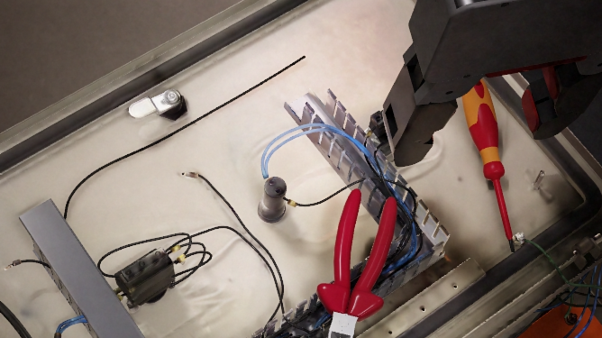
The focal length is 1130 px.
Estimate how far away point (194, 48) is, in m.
1.078
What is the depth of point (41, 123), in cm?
104.1
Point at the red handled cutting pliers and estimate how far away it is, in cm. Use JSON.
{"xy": [339, 293], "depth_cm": 94.0}
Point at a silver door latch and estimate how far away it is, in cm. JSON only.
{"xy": [168, 97], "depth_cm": 104.3}
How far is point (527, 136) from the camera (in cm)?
109.6
